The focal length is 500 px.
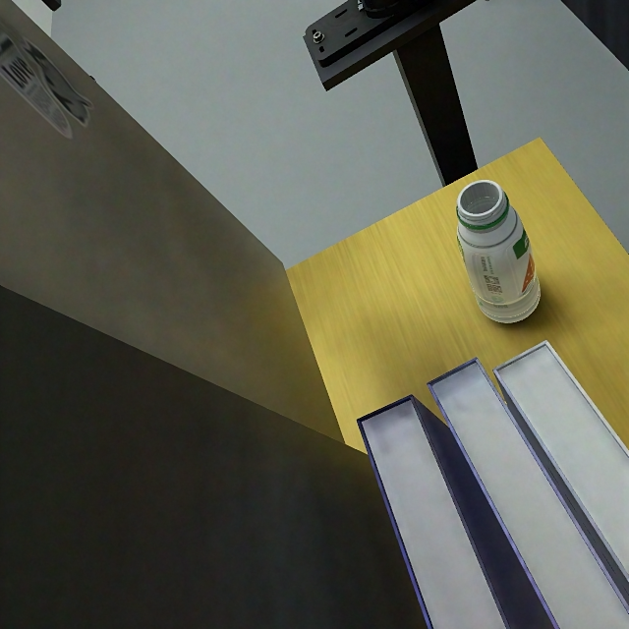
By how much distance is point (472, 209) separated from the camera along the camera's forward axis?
44.9 cm

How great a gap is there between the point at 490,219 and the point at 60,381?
1.133 ft

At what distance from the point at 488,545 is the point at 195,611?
18.7 cm

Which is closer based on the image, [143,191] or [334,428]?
[143,191]

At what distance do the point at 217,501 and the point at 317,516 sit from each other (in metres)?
0.087

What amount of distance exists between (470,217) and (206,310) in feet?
0.732

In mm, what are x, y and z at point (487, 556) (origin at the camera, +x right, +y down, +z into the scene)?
(90, 126, 261)

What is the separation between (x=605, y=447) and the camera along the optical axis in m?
0.255

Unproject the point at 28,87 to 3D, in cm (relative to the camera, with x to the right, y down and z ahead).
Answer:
(-14.7, -11.6, 25.7)

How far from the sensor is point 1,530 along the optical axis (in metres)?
0.112

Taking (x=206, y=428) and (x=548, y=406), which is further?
(x=548, y=406)

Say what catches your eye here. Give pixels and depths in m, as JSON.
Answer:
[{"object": "white bottle", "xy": [493, 230], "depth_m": 0.410}]

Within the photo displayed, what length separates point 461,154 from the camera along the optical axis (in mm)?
710

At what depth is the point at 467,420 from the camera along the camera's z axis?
0.291 m

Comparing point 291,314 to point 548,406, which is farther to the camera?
point 291,314

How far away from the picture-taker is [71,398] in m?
0.146

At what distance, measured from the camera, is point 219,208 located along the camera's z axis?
44.2 cm

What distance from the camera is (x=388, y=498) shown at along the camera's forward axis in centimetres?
27.5
